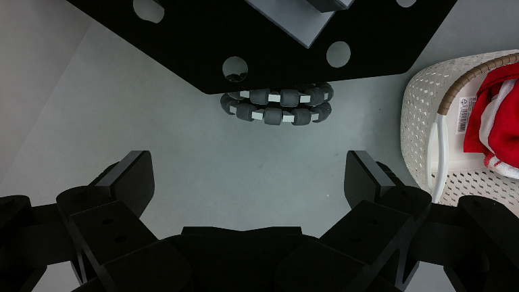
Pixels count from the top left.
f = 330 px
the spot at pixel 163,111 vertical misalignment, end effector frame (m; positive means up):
-0.06
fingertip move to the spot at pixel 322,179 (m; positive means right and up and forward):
[0.11, -0.19, 0.38]
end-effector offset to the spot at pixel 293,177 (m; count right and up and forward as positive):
[0.06, -0.18, 0.38]
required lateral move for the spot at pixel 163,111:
left
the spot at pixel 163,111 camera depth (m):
0.52
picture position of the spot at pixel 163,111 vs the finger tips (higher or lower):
higher
